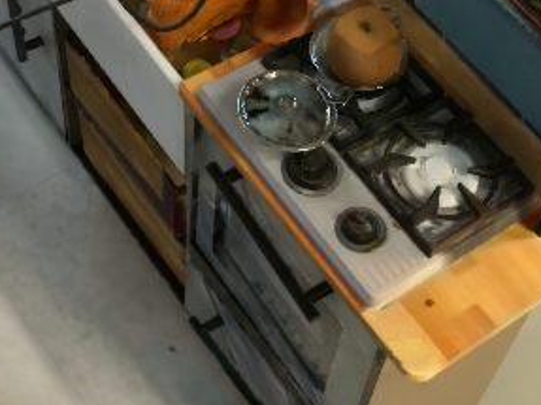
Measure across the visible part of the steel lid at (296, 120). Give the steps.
Physical size ≈ 9.9 cm
Edge pixels: (252, 77), (320, 144)
Size in the image = √((320 − 252)² + (144 − 77)²) = 95 px
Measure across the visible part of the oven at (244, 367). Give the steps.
Physical size ≈ 5.2 cm
Edge pixels: (230, 378), (262, 354)
Size in the image = √((262 − 230)² + (378 − 354)²) = 40 px
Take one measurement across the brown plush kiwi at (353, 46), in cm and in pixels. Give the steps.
Physical size ≈ 7.4 cm
Edge pixels: (326, 46), (401, 46)
Size in the image = 401 − 326 = 75 px
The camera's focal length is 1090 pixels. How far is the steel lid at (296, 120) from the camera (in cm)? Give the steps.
Distance = focal length × physical size ÷ size in the image = 1090 × 9.9 ÷ 95 = 113.6 cm
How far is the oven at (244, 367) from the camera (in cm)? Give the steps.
Distance = focal length × physical size ÷ size in the image = 1090 × 5.2 ÷ 40 = 141.7 cm
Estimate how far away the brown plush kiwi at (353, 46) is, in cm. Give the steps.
Distance = focal length × physical size ÷ size in the image = 1090 × 7.4 ÷ 75 = 107.5 cm
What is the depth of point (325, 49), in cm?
113.2
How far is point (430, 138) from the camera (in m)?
1.106
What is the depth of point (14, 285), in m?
1.612
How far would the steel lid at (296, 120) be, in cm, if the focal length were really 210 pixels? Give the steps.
Distance = focal length × physical size ÷ size in the image = 210 × 9.9 ÷ 95 = 21.9 cm
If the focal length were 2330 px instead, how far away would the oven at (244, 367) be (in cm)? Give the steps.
Distance = focal length × physical size ÷ size in the image = 2330 × 5.2 ÷ 40 = 302.9 cm
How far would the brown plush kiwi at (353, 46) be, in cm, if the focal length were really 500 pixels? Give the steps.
Distance = focal length × physical size ÷ size in the image = 500 × 7.4 ÷ 75 = 49.3 cm
